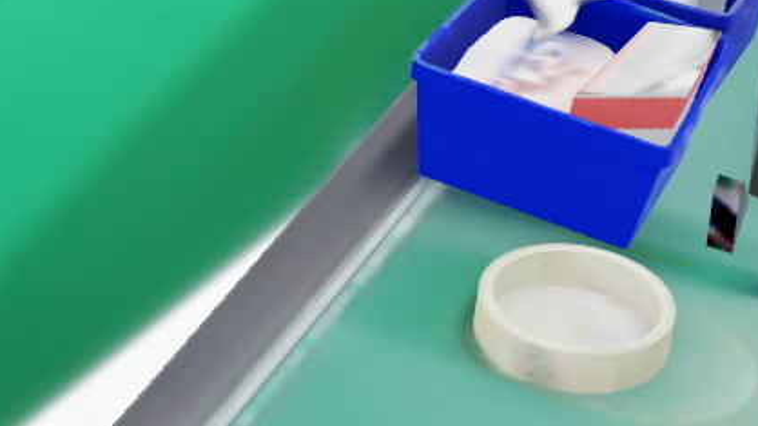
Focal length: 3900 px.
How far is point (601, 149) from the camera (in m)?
1.702
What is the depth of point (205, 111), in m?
1.812
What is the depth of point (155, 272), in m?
1.698
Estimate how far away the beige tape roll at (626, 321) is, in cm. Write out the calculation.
Actual size ≈ 8.3 cm
Edge pixels: (477, 303), (671, 333)
Size in pixels = √((671 - 477)² + (333 - 303)²) = 196 px
Depth = focal length × actual size / size in pixels = 3900 × 8.3 / 196 = 165.2 cm
